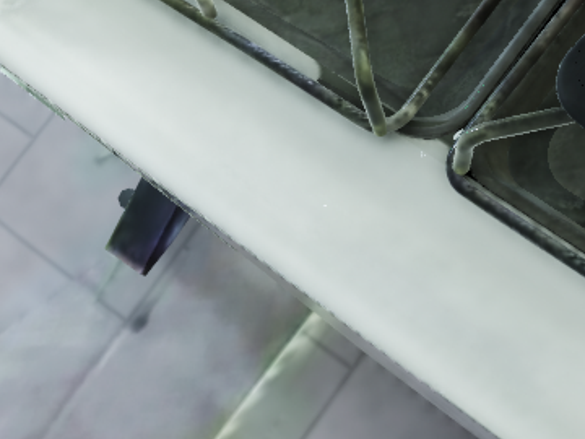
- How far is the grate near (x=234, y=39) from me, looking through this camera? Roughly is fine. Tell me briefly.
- 49 cm, roughly.
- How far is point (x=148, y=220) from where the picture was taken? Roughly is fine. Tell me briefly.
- Depth: 137 cm.
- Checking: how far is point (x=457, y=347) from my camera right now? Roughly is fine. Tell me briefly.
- About 41 cm.
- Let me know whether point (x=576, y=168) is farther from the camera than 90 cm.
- nope
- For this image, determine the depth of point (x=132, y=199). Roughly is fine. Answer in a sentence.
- The camera is 138 cm from point (x=132, y=199).
